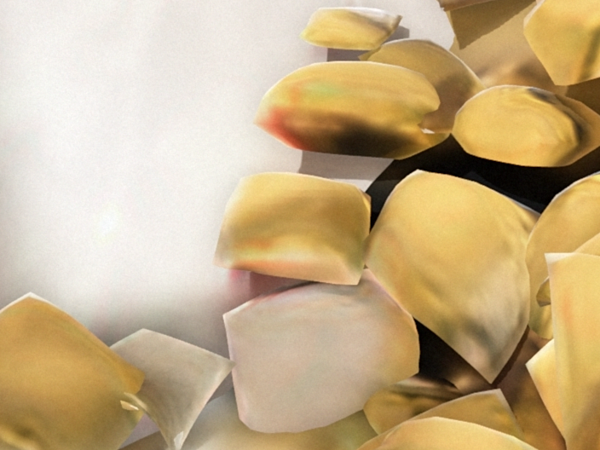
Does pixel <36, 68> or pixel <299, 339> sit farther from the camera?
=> pixel <36, 68>
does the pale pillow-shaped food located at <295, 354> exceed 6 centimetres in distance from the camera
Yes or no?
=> yes
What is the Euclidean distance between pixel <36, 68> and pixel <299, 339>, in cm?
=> 9.9 centimetres
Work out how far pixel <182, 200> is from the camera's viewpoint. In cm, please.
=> 16.7 centimetres
